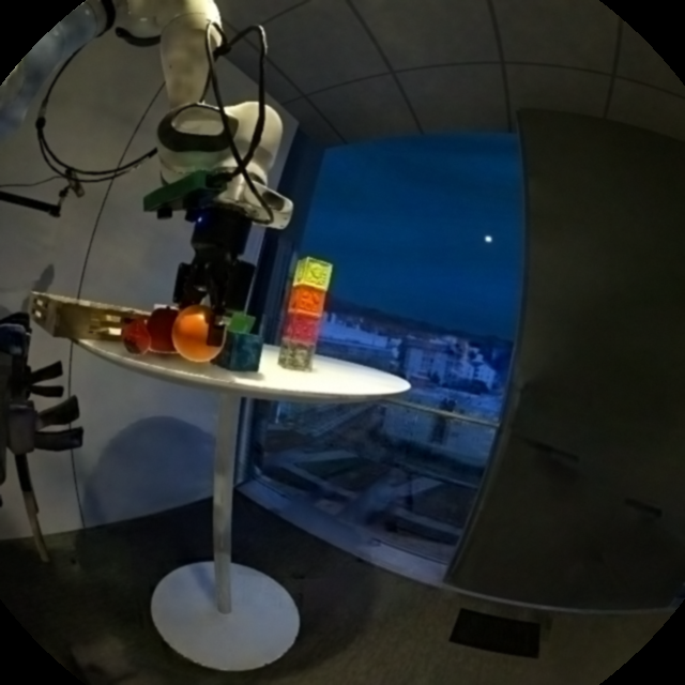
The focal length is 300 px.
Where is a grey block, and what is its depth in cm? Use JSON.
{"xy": [294, 356], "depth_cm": 54.5}
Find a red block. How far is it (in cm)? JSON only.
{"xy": [313, 306], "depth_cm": 55.5}
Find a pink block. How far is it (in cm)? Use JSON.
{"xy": [295, 332], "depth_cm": 54.4}
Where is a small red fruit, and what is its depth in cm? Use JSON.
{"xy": [140, 341], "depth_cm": 31.7}
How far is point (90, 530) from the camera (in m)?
0.854
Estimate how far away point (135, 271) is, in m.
1.058
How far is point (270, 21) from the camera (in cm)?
80.0
